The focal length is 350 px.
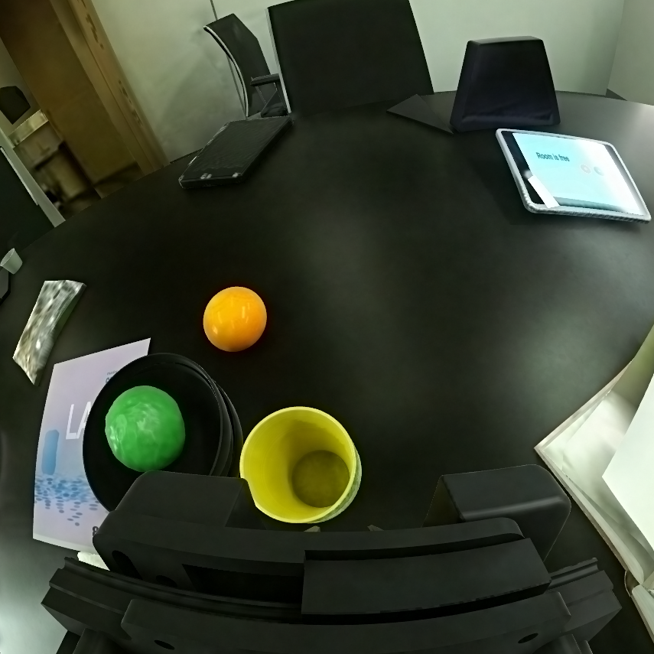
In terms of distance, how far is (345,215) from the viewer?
0.51 meters

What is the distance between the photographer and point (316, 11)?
2.345 ft

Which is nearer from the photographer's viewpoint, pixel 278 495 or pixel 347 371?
pixel 278 495

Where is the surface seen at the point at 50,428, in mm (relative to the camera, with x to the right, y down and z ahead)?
(-428, 147, 395)

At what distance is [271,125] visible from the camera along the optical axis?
71.6 centimetres

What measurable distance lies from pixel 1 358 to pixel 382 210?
33.36 inches

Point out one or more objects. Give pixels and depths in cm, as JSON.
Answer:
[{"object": "black curved panel", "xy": [262, 81], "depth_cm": 124.0}, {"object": "dark trapezoidal block", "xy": [512, 87], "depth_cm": 52.7}, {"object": "green ball", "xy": [139, 417], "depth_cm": 25.7}, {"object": "tablet", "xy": [562, 171], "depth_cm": 43.3}, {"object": "yellow cup", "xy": [283, 470], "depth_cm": 26.5}]

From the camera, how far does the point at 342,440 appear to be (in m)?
0.23

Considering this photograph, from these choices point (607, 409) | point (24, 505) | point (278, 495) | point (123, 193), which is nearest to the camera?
point (278, 495)

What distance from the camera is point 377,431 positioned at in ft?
1.08

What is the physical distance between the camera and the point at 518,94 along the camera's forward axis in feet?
1.78

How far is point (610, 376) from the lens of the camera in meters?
0.30

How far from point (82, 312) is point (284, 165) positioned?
476 mm

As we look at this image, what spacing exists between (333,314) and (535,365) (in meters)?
0.24

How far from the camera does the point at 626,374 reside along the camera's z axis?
0.27m

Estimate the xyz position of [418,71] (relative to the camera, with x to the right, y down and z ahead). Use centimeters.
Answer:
(27.4, -81.0, 85.5)

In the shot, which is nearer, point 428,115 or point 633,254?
point 633,254

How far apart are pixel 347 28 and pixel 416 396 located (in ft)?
3.44
